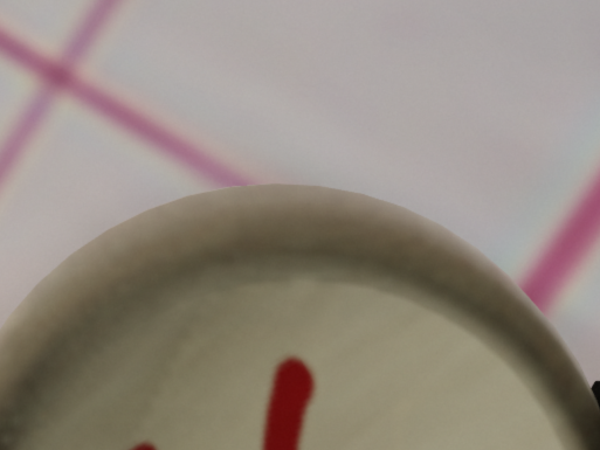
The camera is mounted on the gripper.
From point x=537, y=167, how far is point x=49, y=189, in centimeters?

roughly 4.7 centimetres

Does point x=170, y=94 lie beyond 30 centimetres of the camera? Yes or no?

no

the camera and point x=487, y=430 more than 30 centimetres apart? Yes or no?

no

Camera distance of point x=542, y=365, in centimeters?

roughly 11.8 centimetres

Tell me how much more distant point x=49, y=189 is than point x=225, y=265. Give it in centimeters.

roughly 5.9 centimetres

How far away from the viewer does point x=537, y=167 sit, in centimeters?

roughly 17.5 centimetres

